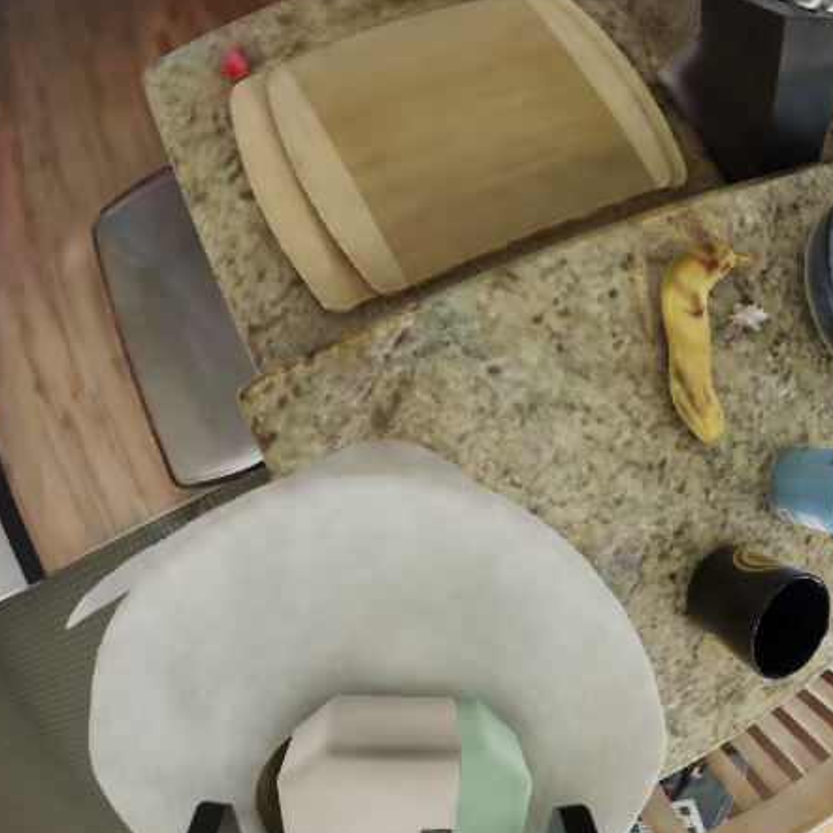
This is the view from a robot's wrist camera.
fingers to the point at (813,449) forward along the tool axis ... 250mm
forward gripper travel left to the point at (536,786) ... 7mm
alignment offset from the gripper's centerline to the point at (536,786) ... right: 31mm and up: 2mm
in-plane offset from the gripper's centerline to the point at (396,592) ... right: 1mm and up: 47mm
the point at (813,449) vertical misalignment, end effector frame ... up: 28mm
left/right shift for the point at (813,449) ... right: 335mm
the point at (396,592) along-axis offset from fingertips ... 16mm
